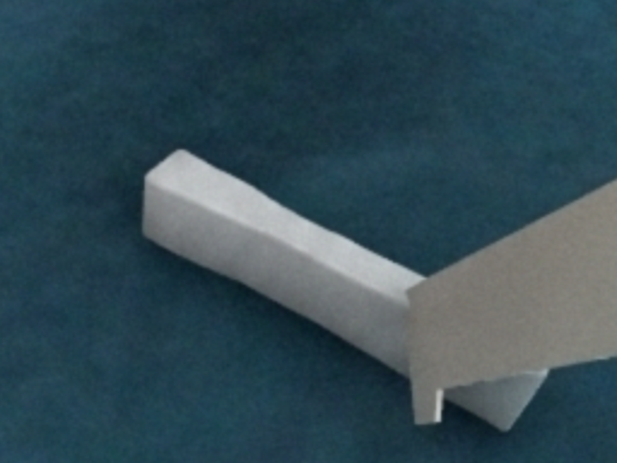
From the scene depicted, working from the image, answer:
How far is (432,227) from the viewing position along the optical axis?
0.557ft

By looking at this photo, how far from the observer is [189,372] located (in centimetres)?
12.9

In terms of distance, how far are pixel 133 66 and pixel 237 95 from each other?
0.101 ft

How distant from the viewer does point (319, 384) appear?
13.3 centimetres

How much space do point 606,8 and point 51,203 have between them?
19.8 centimetres

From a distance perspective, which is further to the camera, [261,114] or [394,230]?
[261,114]

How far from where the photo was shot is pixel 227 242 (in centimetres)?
13.9

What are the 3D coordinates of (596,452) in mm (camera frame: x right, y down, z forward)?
(46, 36, 136)

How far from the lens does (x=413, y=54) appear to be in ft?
0.74

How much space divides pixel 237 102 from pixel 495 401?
0.10 m

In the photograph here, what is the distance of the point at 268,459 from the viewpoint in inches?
4.75

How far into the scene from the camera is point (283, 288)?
0.14m

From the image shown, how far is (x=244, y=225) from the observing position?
134 mm

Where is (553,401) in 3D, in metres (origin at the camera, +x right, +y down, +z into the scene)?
(0.041, 0.030, 0.141)

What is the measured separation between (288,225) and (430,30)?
125 mm

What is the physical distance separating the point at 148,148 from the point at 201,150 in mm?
13

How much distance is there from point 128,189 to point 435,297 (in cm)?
7.5

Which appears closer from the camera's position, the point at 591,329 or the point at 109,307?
the point at 591,329

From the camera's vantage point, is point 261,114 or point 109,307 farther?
point 261,114

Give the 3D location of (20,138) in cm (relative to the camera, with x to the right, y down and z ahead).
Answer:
(-7.0, -2.3, 16.7)

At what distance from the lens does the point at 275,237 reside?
0.13 metres

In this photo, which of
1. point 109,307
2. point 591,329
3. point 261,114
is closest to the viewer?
point 591,329

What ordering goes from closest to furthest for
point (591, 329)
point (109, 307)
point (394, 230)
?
1. point (591, 329)
2. point (109, 307)
3. point (394, 230)
